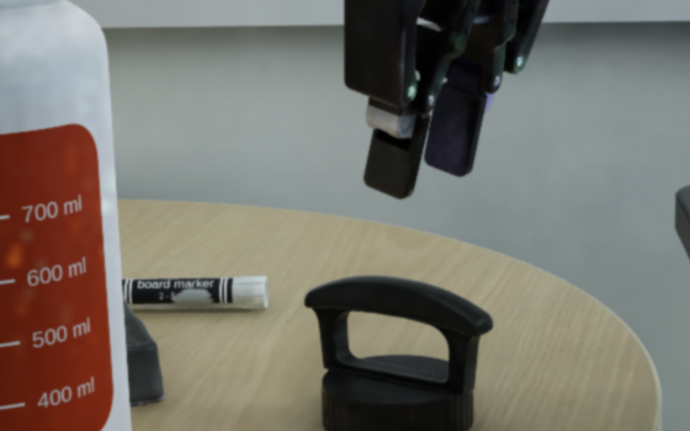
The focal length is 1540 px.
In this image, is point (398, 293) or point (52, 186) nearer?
point (52, 186)

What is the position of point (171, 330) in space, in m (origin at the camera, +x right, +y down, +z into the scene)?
(-0.093, 0.062, 0.844)

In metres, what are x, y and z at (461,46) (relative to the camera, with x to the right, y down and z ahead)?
(0.046, -0.067, 0.613)

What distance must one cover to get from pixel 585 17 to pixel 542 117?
84 millimetres

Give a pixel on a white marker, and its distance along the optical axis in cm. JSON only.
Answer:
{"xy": [206, 297], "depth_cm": 87.1}

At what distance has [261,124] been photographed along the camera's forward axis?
3.813 ft

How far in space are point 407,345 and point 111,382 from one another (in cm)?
32.2

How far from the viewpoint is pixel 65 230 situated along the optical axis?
478 millimetres

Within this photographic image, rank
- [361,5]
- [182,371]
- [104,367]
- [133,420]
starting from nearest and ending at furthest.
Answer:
[104,367] → [361,5] → [133,420] → [182,371]

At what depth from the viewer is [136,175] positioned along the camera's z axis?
1177 mm

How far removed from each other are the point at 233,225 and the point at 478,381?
35.9cm

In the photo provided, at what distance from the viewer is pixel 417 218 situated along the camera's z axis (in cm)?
117.5

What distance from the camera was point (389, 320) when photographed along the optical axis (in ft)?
2.791

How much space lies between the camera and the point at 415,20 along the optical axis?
583 mm

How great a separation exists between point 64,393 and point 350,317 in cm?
38.3

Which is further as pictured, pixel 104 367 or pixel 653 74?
pixel 653 74

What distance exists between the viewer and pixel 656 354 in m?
1.194

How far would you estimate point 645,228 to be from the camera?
3.832 feet
